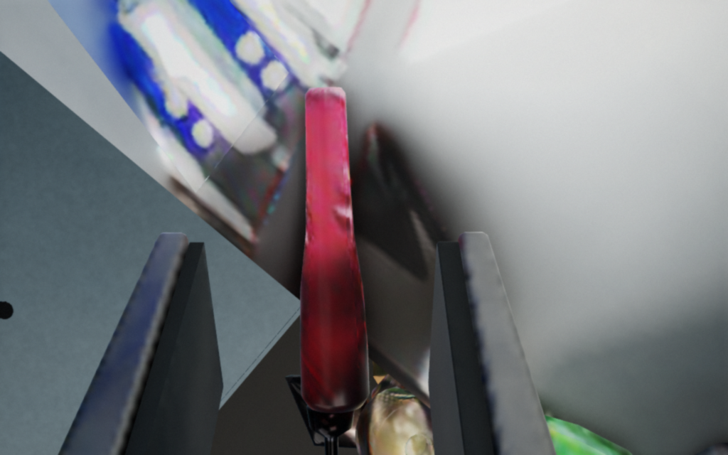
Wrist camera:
| the spot at (261,308) depth along approach from the fingertips | 13.2 inches |
| the spot at (331,397) depth along approach from the fingertips | 0.4 inches |
| the spot at (550,430) depth along approach from the fingertips | 0.4 inches |
| the spot at (261,308) left/right of gripper | Left |
| left or right from the jaws to the spot at (550,430) | Right |
